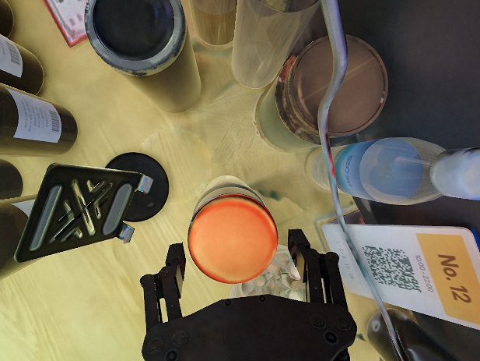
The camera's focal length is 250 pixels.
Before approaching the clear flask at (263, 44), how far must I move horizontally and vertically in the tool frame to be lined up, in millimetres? 34 mm to the right / 126 mm up
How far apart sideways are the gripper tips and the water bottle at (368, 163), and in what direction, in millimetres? 123 mm to the right
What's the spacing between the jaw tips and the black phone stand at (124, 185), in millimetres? 124 mm
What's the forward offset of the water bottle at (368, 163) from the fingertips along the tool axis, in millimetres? 57 mm
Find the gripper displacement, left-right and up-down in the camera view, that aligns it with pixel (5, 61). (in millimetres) 244 mm to the left / 111 mm up
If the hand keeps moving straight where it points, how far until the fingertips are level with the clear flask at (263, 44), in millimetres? 113 mm
